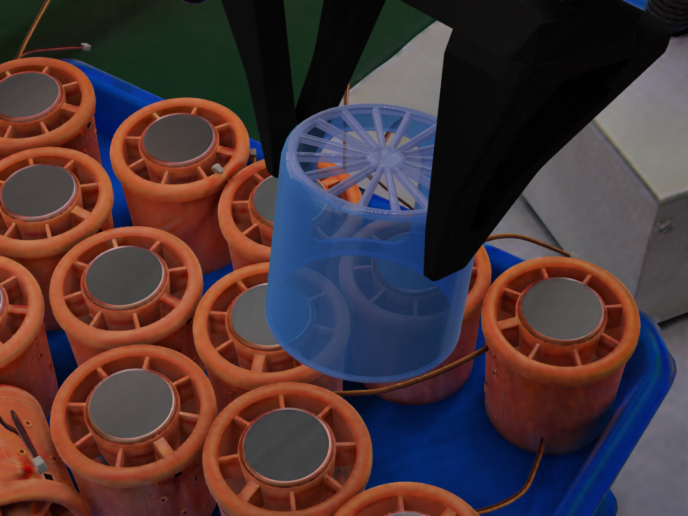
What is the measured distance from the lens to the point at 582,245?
72.5cm

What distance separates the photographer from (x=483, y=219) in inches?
13.13

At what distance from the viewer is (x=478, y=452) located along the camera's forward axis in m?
0.515

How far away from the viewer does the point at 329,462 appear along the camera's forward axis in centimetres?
44.7

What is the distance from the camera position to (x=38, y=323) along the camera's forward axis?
19.46 inches

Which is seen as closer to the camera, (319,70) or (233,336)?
(319,70)

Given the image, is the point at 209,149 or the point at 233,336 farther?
the point at 209,149

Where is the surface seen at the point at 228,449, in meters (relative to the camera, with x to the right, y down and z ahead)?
(-0.040, 0.067, 0.470)

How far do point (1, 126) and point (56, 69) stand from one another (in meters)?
0.040

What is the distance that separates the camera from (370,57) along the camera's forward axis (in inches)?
34.98

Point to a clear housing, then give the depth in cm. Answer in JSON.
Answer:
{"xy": [332, 263], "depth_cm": 33.9}

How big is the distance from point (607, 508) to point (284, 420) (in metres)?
0.216

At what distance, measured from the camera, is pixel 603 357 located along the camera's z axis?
47.6 cm

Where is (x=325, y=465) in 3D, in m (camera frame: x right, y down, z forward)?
(-0.006, 0.069, 0.446)

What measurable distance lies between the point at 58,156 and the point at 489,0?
1.026ft

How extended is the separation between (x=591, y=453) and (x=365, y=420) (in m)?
0.088

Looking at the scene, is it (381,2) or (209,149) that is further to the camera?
(209,149)

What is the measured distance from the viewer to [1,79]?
58.8 centimetres
